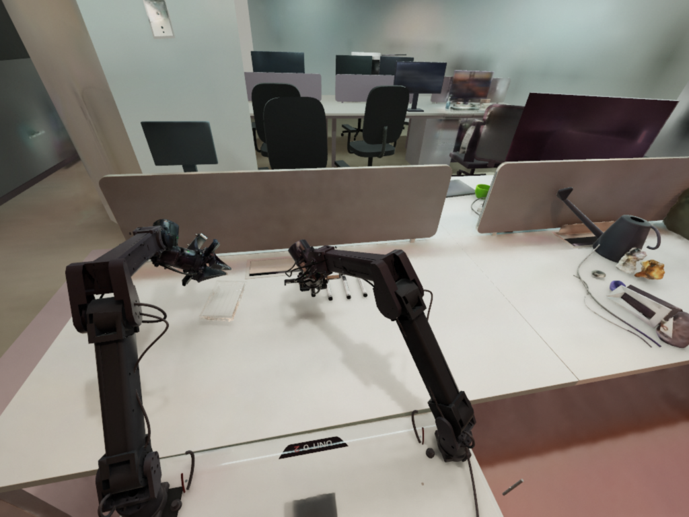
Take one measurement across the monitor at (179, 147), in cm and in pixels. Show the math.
Actual span ≈ 20.5 cm
Opposite edges: (179, 121), (179, 164)
Span in pixels = 164 − 121 = 43 px
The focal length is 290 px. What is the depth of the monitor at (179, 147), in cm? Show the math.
Depth = focal length × actual span / span in pixels = 290 × 20.5 / 43 = 138.3 cm
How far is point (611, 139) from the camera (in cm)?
134.4
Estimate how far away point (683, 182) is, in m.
1.375
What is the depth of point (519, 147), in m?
1.408
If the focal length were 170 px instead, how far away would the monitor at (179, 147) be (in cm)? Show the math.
Depth = focal length × actual span / span in pixels = 170 × 20.5 / 43 = 81.0 cm
